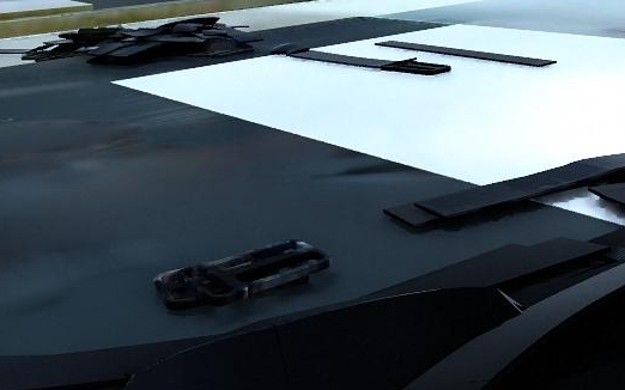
(1) Give me the range from the camera to the point at [383, 294]. Use inches. Roughly is fine.
Solution: 7 in
(2) The black clip @ [225, 279] is how far from the camera? Use inches. Roughly is fine.
Solution: 8 in
(3) What's the camera depth reading for the point at [180, 95]? Use inches. Roughly is fine.
Solution: 17 in
(4) Need the farther of the point at [430, 376] and the point at [515, 130] from the camera.
Solution: The point at [515, 130]
(5) In this picture, how far from the camera is the point at [453, 147]? Use inches. Roughly is fine.
Solution: 12 in
(6) Guess how far the point at [244, 292] is from the lens. Use inches. Roughly is fine.
Solution: 7 in
